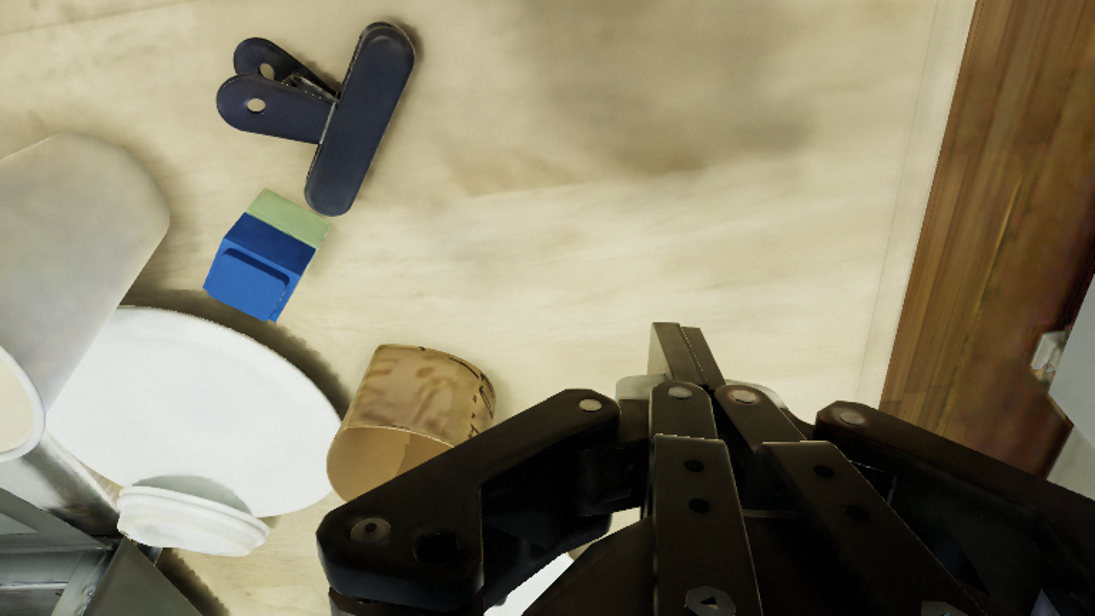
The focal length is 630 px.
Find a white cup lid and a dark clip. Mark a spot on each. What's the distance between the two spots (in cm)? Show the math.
White cup lid: at (139, 504), depth ≈ 38.2 cm
Dark clip: at (367, 77), depth ≈ 22.9 cm
Gap in the image plane ≈ 27.3 cm
Depth gap = 38.2 - 22.9 = 15.3 cm
Distance = sqrt(gap in the image plane^2 + depth gap^2) = sqrt(27.3^2 + 15.3^2) = 31.3 cm
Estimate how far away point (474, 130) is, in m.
0.256
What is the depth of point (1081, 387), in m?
1.286
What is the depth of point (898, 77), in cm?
23.5
